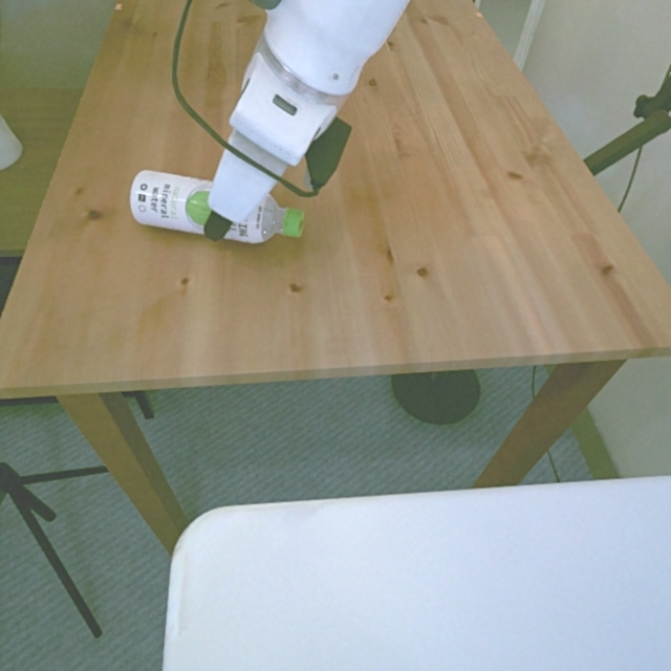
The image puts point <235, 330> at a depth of 527 mm.
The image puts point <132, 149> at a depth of 711 mm.
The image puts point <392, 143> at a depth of 757 mm.
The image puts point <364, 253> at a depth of 609 mm.
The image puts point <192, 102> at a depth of 796 mm.
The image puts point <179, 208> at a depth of 567 mm.
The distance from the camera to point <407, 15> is 1050 mm.
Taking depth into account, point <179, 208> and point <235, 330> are 157 mm apart.
